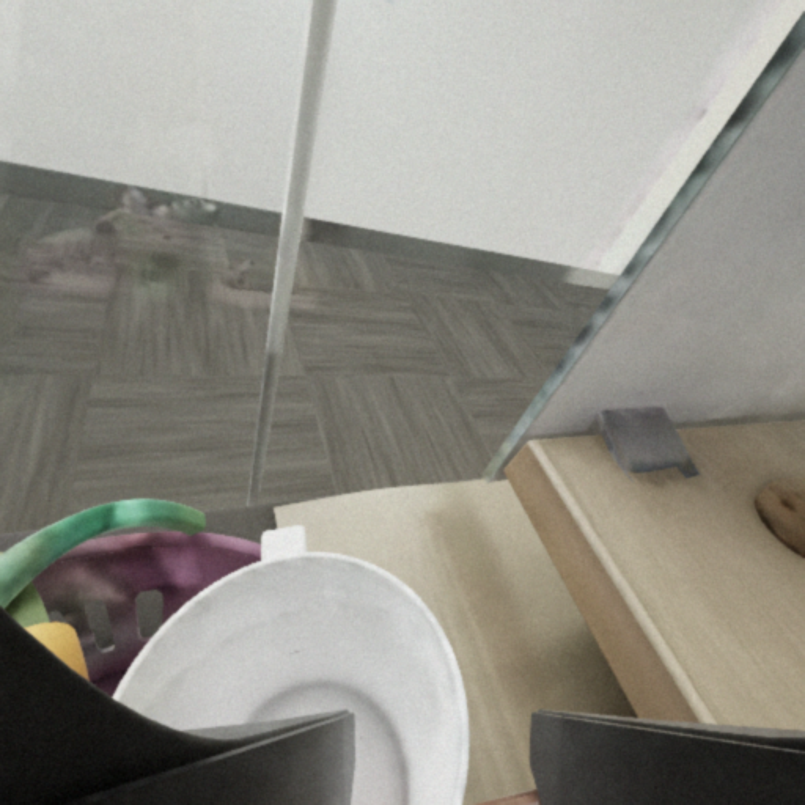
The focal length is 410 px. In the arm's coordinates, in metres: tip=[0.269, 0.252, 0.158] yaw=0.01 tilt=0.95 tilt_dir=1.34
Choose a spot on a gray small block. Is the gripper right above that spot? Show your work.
Gray small block: pixel (629, 431)
Where the gripper would land: (351, 766)
Error right in the picture ~ 0.130 m
Error up in the picture ~ 0.138 m
Picture right, in the arm's axes = (cos(yaw), sin(yaw)) = (cos(0.01), sin(0.01)) = (1.000, 0.010)
Picture up, in the arm's axes = (-sin(yaw), cos(yaw)) = (-0.010, 1.000)
Move = error right * picture right + error up * picture up = 0.130 * (1.000, 0.010) + 0.138 * (-0.010, 1.000) = (0.129, 0.139) m
New position = tip + move = (0.269, 0.252) + (0.129, 0.139) = (0.398, 0.391) m
Distance to move = sqrt(0.129**2 + 0.139**2) = 0.190 m
Lined up (within 0.02 m)? 0.190 >= 0.02, so no
